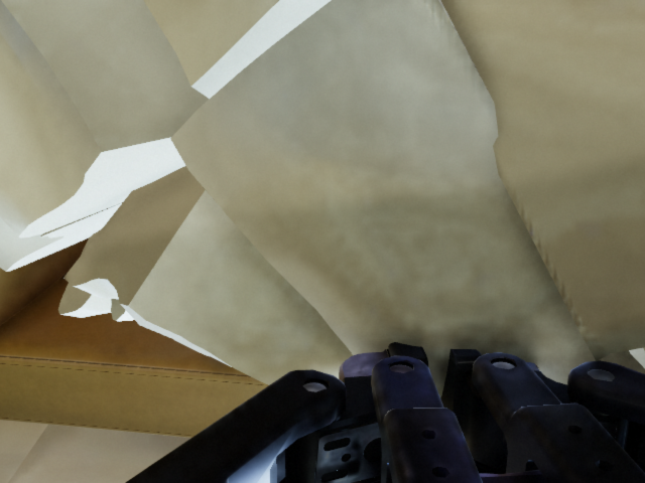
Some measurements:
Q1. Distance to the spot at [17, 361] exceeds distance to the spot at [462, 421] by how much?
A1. 525mm.

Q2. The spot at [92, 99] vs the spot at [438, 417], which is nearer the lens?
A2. The spot at [438, 417].

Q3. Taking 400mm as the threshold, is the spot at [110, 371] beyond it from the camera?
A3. Yes.

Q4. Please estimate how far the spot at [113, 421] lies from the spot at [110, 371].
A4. 71mm.

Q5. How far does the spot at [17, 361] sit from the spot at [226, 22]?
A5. 634mm.

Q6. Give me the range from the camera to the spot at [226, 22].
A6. 130mm.

